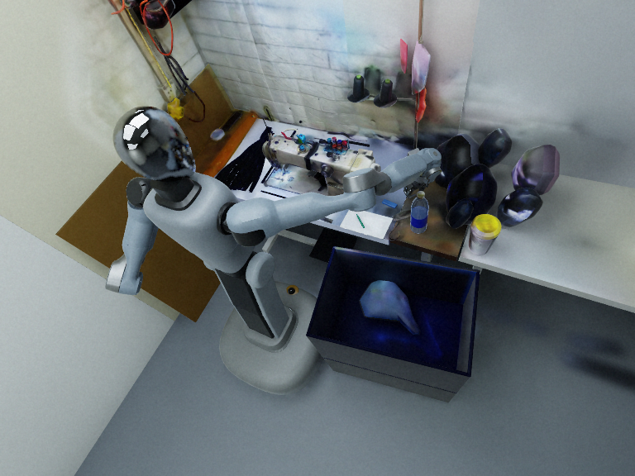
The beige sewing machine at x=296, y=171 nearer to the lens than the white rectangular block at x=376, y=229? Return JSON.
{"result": false}
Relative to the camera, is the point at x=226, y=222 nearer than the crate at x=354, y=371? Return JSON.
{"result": true}
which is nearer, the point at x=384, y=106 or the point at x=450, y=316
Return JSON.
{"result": "point at x=384, y=106"}
